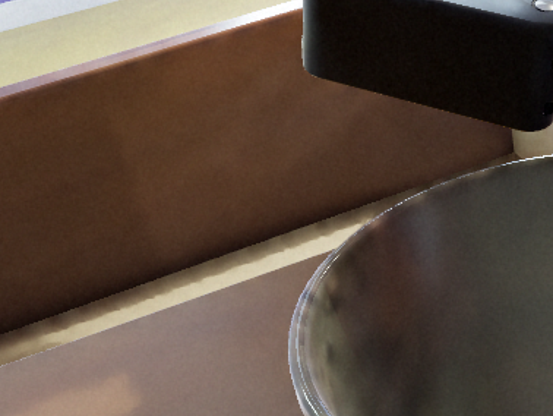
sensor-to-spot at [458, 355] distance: 16 centimetres
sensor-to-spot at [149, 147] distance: 50 centimetres
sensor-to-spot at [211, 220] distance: 52 centimetres
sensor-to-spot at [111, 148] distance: 49 centimetres
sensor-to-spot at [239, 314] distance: 27 centimetres
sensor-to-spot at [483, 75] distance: 22 centimetres
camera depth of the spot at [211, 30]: 49 centimetres
